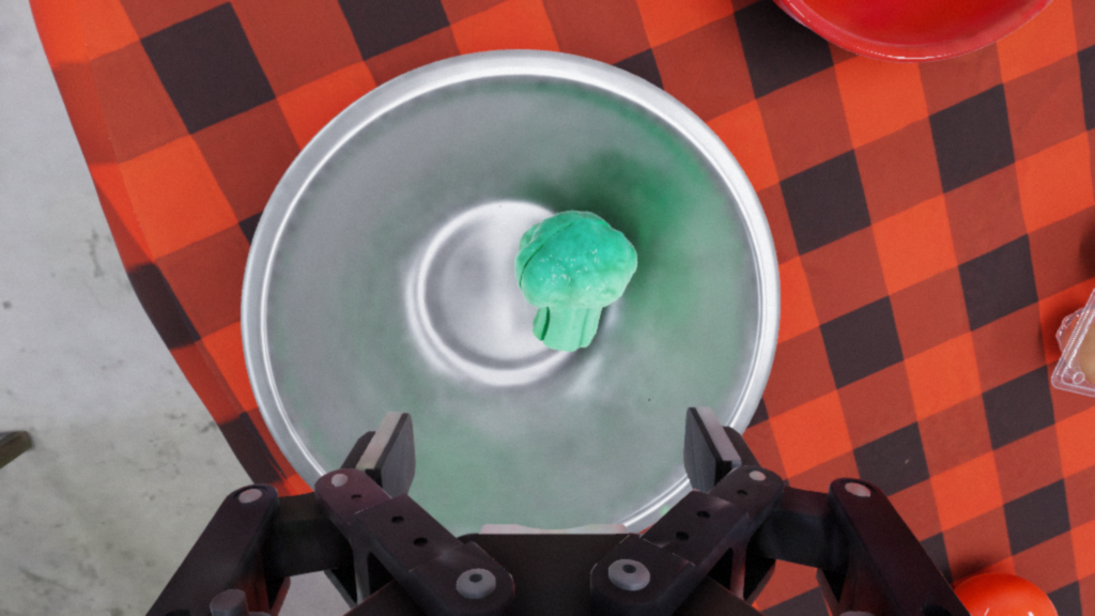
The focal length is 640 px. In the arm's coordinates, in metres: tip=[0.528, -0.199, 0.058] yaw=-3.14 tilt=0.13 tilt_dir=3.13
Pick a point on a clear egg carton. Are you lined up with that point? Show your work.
Clear egg carton: at (1074, 329)
Spot straight below the gripper: (520, 319)
Offset right in the image: about 0.280 m
Offset up in the image: about -0.009 m
Image right, in the arm's axes = (cos(yaw), sin(yaw)) = (cos(-3.14), sin(-3.14)) = (-1.000, -0.002)
Image up, in the arm's axes = (-sin(yaw), cos(yaw)) = (0.002, -1.000)
Move = offset right * image right + offset up * image up = 0.280 * (-1.000, -0.002) + (-0.009) * (0.002, -1.000) = (-0.280, 0.008) m
Goal = tip + move = (0.528, -0.199) + (-0.280, 0.008) = (0.248, -0.191) m
Distance to move = sqrt((-0.280)^2 + 0.008^2) = 0.280 m
Lined up (within 0.02 m)? 0.280 >= 0.02, so no
